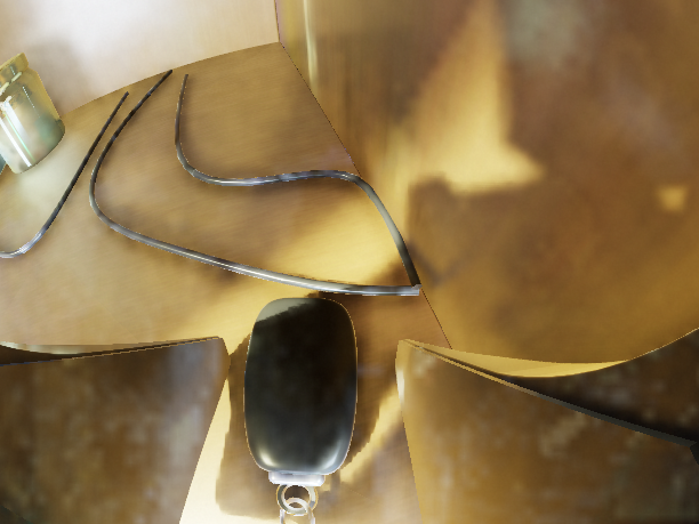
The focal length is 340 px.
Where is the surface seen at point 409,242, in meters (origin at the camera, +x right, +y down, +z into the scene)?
(0.021, -0.007, 0.118)

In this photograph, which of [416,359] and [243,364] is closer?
[416,359]

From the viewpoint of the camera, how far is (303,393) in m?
0.084

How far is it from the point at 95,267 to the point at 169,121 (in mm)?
112

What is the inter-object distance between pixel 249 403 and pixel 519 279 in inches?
2.93

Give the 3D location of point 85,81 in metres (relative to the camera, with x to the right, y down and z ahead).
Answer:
(-0.236, -0.161, 0.203)

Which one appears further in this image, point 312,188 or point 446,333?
point 312,188

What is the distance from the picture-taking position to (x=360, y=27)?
0.096m

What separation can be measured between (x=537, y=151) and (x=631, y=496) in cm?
5.1

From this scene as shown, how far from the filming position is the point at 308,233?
131 mm

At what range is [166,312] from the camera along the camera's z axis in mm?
111

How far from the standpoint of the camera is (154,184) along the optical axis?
0.491ft

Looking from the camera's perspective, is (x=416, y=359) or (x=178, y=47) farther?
(x=178, y=47)

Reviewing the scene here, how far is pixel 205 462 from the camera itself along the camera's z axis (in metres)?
0.083

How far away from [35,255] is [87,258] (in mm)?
46

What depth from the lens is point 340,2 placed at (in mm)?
103

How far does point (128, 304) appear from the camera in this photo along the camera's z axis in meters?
0.112
